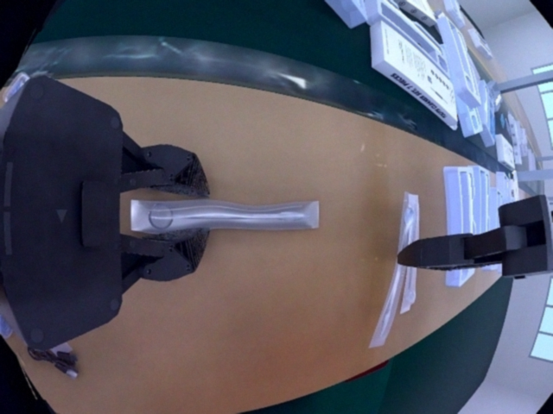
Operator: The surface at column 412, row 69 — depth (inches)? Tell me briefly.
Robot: Roughly 12.3 inches.
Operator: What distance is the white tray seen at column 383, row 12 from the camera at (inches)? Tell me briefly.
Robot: I'd say 12.3 inches.
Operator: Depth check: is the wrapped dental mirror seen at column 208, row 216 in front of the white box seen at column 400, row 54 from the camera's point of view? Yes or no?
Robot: yes
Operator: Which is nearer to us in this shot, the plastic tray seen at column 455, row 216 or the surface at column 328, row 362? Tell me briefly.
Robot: Should be the surface at column 328, row 362.
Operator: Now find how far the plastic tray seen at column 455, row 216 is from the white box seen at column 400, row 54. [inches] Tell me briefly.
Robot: My estimate is 12.0 inches.
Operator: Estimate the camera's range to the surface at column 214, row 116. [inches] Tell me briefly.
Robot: The depth is 8.4 inches.
